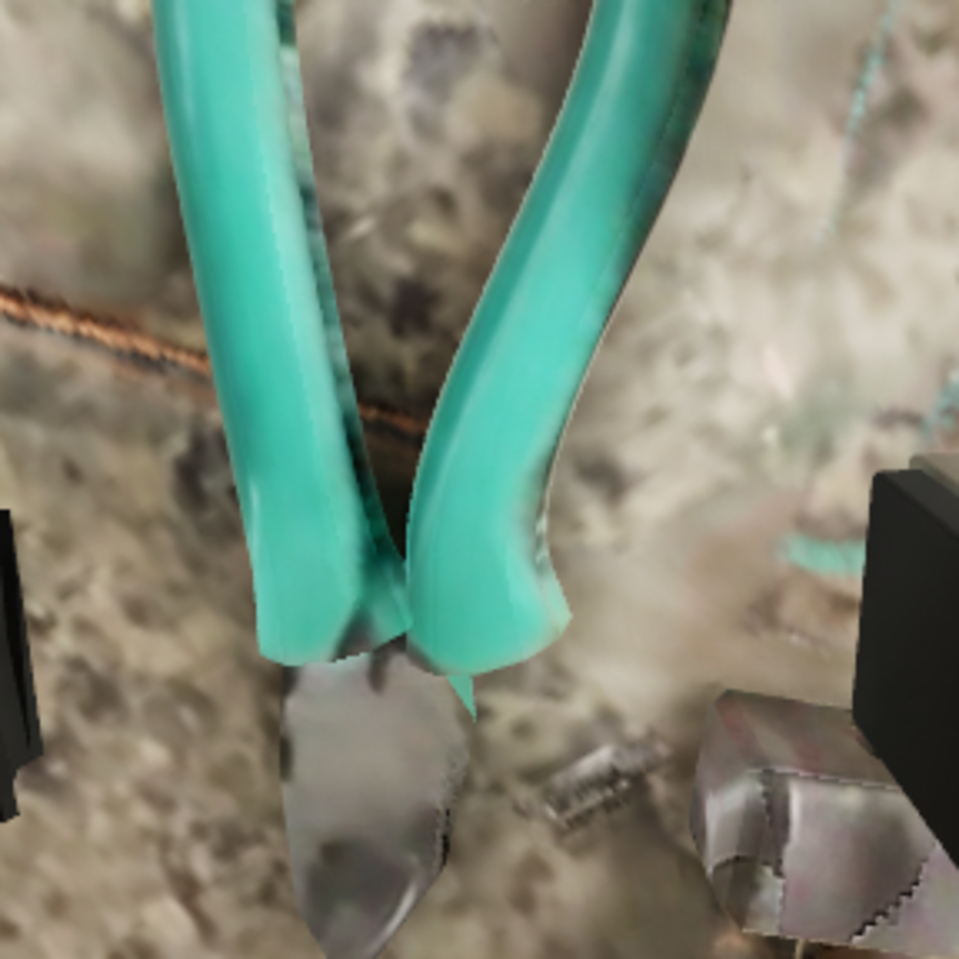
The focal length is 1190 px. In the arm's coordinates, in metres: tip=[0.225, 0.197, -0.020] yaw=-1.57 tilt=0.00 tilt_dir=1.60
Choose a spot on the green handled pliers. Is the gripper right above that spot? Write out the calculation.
Green handled pliers: pixel (361, 880)
Spot straight below the gripper: (437, 442)
Gap right in the picture ≈ -0.011 m
Gap up in the picture ≈ -0.054 m
Picture right, in the arm's axes = (cos(yaw), sin(yaw)) = (cos(-1.57), sin(-1.57)) = (0.001, -1.000)
Picture up, in the arm's axes = (-sin(yaw), cos(yaw)) = (1.000, 0.001)
Move = gap right · picture right + gap up · picture up = -0.011 · (0.001, -1.000) + (-0.054) · (1.000, 0.001) = (-0.054, 0.011) m
New position = tip + move = (0.225, 0.197) + (-0.054, 0.011) = (0.171, 0.208) m
Length of the move = √((-0.054)² + 0.011²) = 0.055 m
Lined up (within 0.02 m)? 0.055 ≥ 0.02, so no
